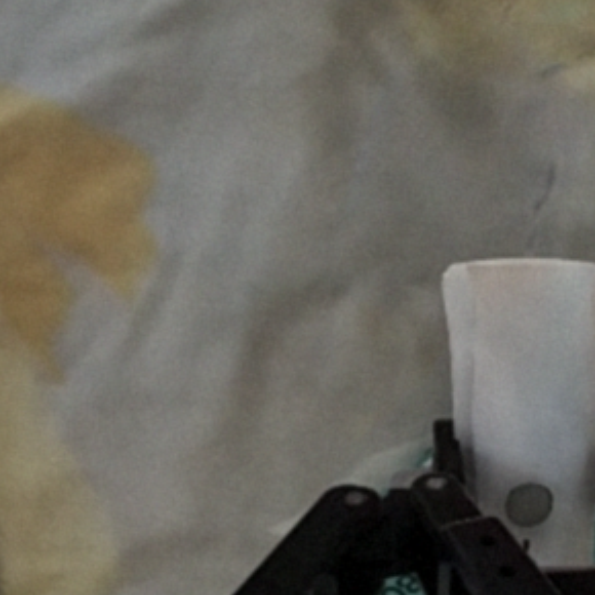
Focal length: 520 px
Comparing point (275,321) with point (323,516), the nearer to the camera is point (323,516).
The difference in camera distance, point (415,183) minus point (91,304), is -1.7 inches.
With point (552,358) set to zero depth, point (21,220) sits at 5.1 inches.
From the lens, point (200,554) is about 10.6 inches away.
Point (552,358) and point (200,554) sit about 9.1 inches from each other.
